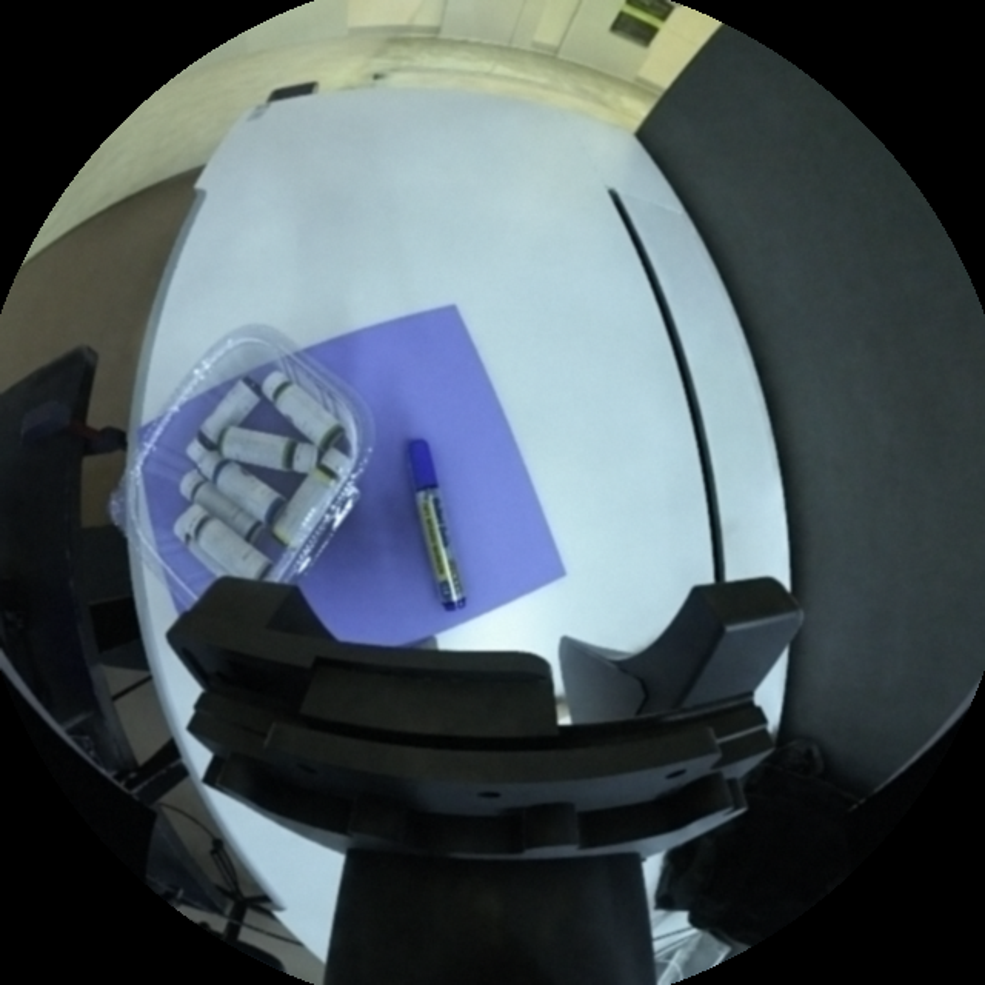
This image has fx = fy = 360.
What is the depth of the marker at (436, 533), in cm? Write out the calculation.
True span ≈ 9.3 cm
Edge pixels: (425, 486), (455, 610)
Span in pixels = √((455 − 425)² + (610 − 486)²) = 128 px
Depth = focal length × true span / span in pixels = 360 × 9.3 / 128 = 26.2 cm
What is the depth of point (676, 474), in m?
0.34
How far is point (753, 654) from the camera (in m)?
0.04
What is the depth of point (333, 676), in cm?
3.7
